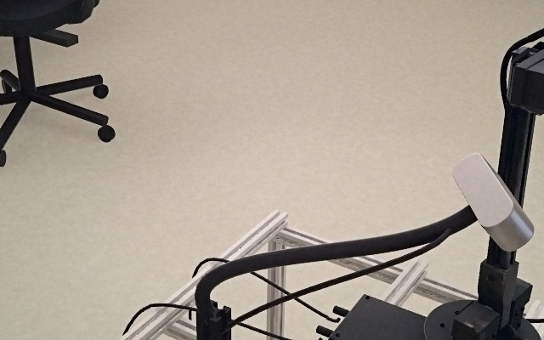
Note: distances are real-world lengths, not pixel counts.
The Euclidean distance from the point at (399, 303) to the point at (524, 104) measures 432 millimetres.
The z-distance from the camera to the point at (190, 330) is 996 millimetres.
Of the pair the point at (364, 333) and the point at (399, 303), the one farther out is the point at (399, 303).
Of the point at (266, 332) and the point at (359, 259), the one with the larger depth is the point at (359, 259).
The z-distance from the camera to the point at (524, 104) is 667 millimetres.
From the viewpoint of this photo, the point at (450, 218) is 571 millimetres away.
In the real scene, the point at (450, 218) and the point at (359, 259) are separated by 562 millimetres, point to point.
